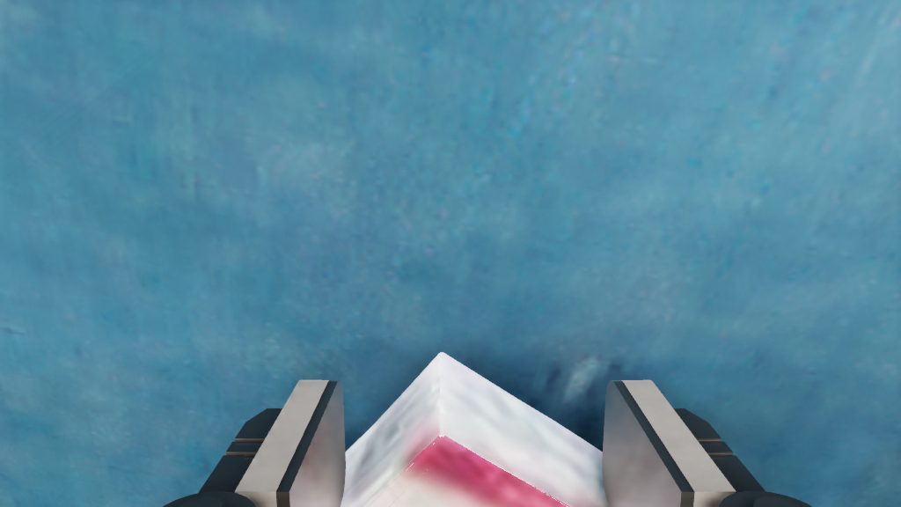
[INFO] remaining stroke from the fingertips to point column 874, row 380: 0.027 m
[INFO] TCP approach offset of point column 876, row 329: 0.022 m
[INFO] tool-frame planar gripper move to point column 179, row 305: left by 0.056 m, then up by 0.019 m
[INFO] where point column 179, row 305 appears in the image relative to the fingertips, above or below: above
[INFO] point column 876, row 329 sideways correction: right by 0.080 m
